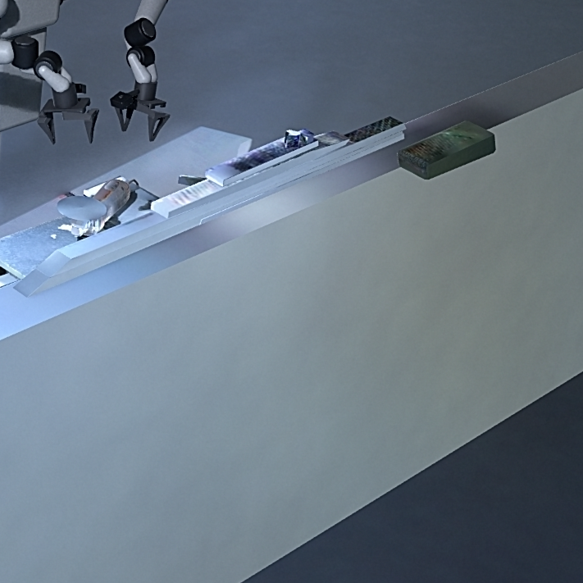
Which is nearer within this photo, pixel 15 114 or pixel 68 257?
pixel 68 257

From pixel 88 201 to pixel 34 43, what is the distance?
405 mm

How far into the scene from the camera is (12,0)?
4436 mm

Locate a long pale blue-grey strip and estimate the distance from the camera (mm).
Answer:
(107, 240), 3689 mm

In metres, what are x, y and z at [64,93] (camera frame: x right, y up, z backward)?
(-0.526, 0.460, -4.223)

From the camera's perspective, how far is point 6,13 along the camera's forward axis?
4.45m

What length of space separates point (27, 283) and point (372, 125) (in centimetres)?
108.0

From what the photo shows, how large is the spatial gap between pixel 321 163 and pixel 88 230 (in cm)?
60.9

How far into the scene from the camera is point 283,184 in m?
4.06

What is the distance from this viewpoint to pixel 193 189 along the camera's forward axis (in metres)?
3.88

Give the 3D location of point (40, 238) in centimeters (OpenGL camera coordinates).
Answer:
(-60.0, 12.7, -436.5)

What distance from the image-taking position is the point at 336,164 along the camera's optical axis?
13.752 feet

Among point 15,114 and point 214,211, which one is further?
point 15,114

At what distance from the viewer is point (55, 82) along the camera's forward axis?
4.20 meters

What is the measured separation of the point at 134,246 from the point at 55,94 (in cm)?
64.5

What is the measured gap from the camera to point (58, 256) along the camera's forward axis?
362.0 centimetres

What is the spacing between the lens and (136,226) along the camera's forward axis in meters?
3.75

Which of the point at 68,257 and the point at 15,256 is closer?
the point at 68,257
